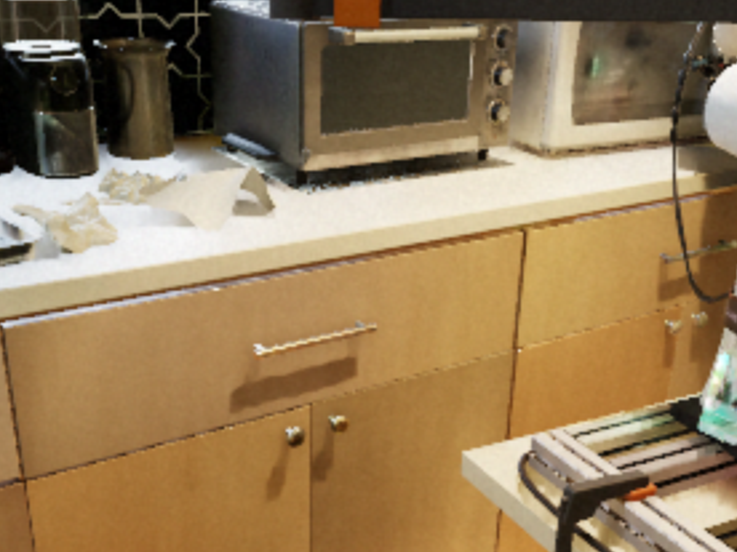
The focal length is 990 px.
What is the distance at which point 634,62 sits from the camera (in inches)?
71.10

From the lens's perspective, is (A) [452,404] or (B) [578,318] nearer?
(A) [452,404]

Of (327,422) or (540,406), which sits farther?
(540,406)

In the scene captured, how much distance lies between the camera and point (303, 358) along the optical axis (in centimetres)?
140.4

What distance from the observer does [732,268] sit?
6.257ft

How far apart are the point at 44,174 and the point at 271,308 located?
1.591 ft

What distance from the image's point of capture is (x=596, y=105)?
1792mm

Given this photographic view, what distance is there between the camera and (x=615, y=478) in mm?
939

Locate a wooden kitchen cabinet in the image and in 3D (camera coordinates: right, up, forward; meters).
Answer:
(263, 348), at (-0.142, -0.099, 1.341)

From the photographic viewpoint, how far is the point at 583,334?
1.72 metres

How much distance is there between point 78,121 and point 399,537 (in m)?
0.84

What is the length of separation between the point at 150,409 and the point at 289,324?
0.22 metres

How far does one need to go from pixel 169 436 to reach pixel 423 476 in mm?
477

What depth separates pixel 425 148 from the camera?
1.66m

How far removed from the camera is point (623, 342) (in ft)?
5.88

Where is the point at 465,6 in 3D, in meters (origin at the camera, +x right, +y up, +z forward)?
(0.052, 0.141, 0.533)

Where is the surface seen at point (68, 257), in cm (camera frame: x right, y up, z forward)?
(-37.2, 2.1, 124.9)

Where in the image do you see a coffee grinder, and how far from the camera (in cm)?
(54, 124), 155.1 cm
